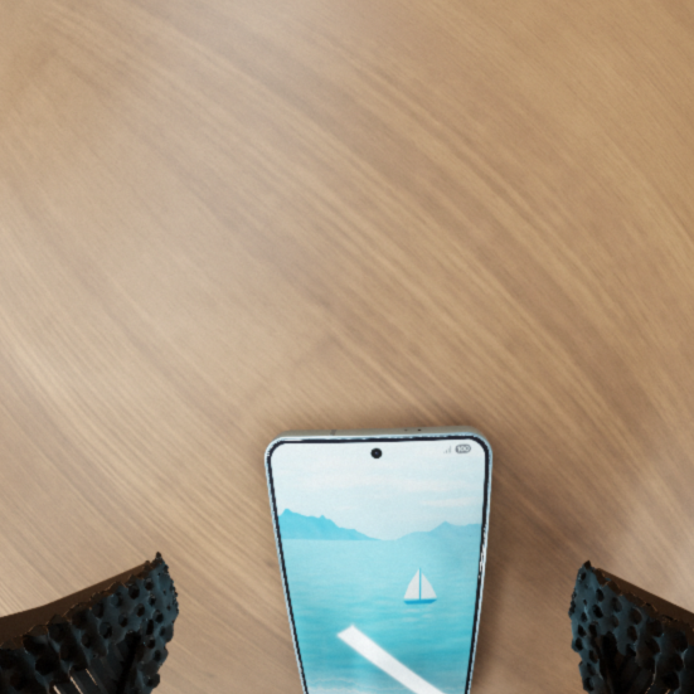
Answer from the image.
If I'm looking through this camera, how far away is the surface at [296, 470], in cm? 13.5 centimeters from the camera.
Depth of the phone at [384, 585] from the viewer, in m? Depth: 0.138 meters.
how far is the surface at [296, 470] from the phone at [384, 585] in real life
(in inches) Estimated: 2.0 inches.
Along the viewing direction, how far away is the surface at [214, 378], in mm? It's about 141 millimeters away.
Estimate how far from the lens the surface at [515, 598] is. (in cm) Depth: 14.5 centimeters.
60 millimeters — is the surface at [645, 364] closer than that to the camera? No
